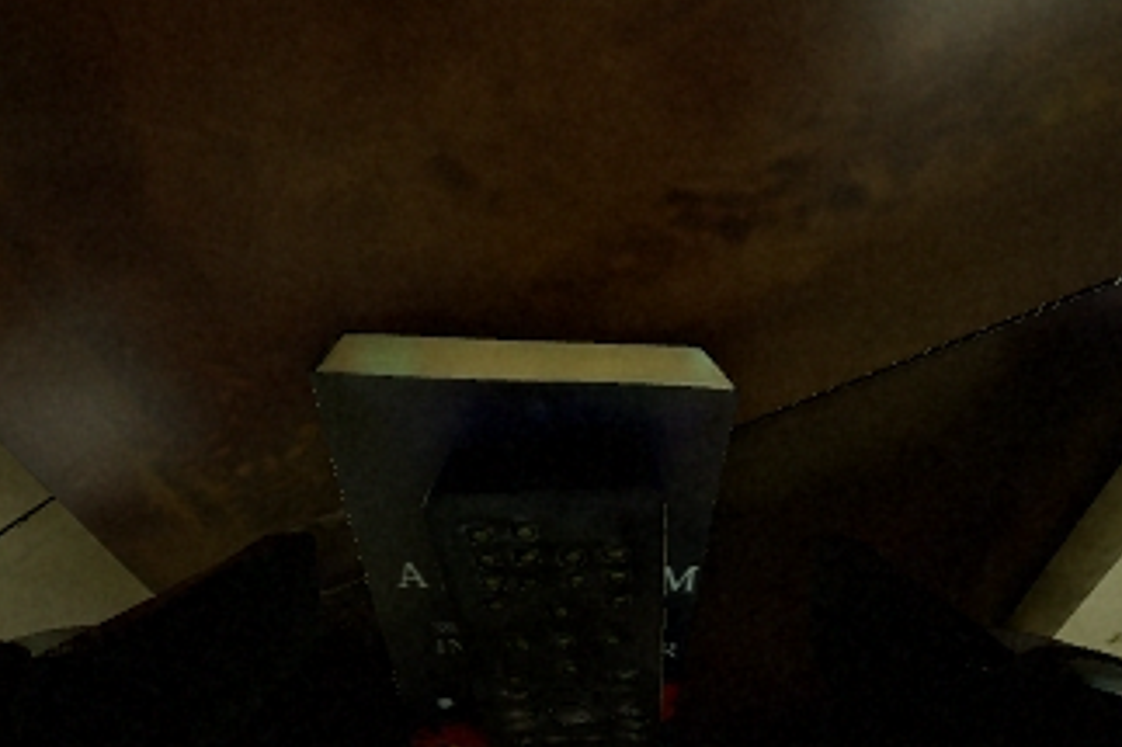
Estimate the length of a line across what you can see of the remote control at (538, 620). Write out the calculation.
Physical size ~ 5.6 cm
Edge pixels: (455, 620), (663, 620)
Apparent size = 663 - 455 = 208 px
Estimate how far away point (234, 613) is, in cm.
6.8
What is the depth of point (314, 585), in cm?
8.8
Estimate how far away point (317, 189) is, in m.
0.15
